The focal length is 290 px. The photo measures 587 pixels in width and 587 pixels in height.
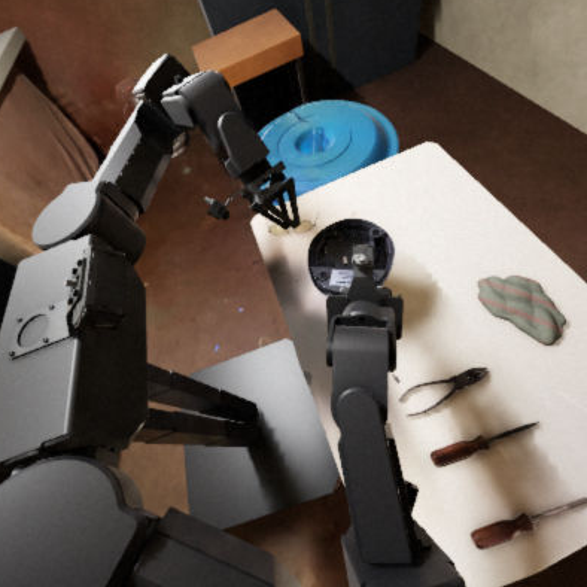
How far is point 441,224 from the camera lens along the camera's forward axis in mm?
742

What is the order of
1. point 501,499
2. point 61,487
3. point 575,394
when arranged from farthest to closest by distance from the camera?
point 575,394, point 501,499, point 61,487

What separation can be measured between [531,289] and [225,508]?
1185 mm

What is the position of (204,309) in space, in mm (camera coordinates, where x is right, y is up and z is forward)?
(-558, -93, 1808)

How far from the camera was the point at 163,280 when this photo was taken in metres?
1.994

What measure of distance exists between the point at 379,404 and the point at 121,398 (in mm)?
288

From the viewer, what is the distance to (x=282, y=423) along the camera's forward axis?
3.828ft

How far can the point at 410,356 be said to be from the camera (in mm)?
613

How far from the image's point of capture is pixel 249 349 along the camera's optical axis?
1616 mm

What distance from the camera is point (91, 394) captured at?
0.974 ft

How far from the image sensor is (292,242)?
82.2cm

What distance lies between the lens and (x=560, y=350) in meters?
0.559

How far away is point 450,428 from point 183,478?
1.330m

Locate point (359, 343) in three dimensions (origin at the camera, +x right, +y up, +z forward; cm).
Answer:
(7.0, -5.2, 31.1)

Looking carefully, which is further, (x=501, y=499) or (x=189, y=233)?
(x=189, y=233)

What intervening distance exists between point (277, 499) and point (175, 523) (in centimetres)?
92.6

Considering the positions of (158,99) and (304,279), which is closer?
(158,99)
